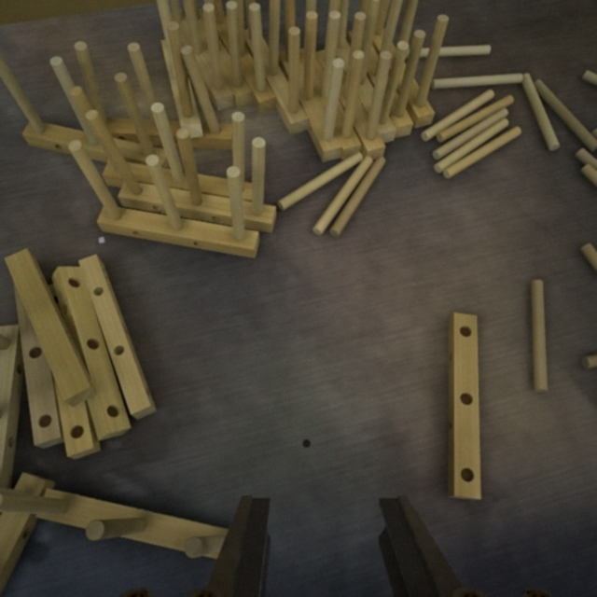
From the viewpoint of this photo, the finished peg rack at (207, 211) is 42.4 centimetres away.
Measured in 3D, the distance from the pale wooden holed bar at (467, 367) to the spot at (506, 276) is 9.9 centimetres.
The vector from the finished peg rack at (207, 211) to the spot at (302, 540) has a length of 26.6 centimetres.
